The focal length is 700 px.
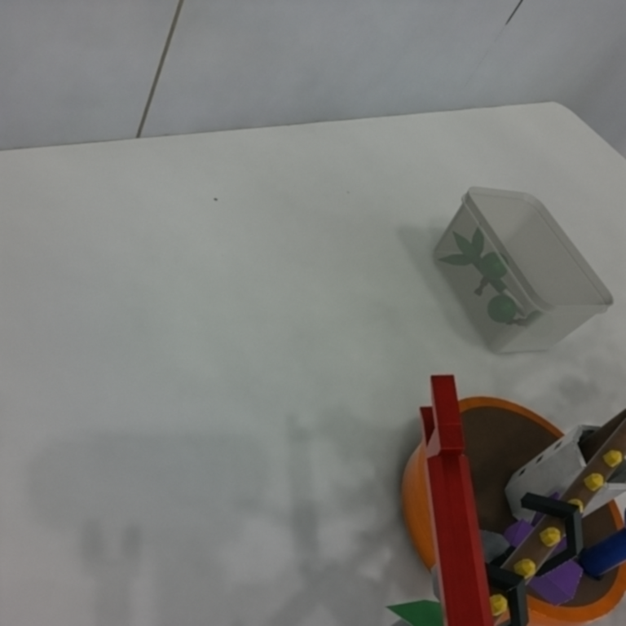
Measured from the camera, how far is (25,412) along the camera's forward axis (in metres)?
0.327

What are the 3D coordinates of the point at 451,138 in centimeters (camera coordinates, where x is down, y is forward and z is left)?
(-18.3, 73.0, -14.4)

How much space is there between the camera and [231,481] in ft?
1.152

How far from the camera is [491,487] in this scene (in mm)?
375

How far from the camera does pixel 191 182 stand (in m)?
0.493

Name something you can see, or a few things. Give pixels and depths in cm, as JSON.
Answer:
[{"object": "translucent container", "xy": [517, 292], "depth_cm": 48.6}, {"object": "red forked bar", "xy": [446, 487], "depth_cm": 19.5}]

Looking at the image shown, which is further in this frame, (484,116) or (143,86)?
(484,116)

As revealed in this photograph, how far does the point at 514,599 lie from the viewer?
8.89 inches

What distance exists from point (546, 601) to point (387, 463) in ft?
0.357

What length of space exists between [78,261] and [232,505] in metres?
0.167

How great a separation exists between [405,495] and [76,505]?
0.174 meters

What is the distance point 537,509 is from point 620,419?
9.4 centimetres

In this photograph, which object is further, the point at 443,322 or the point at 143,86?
the point at 443,322

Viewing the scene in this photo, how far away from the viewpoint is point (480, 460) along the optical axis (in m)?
0.384

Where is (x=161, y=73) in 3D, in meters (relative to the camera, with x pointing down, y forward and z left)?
(-0.161, 0.470, 0.102)

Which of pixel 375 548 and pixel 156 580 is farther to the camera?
pixel 375 548

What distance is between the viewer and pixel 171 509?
0.327 m

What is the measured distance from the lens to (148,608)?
11.59 inches
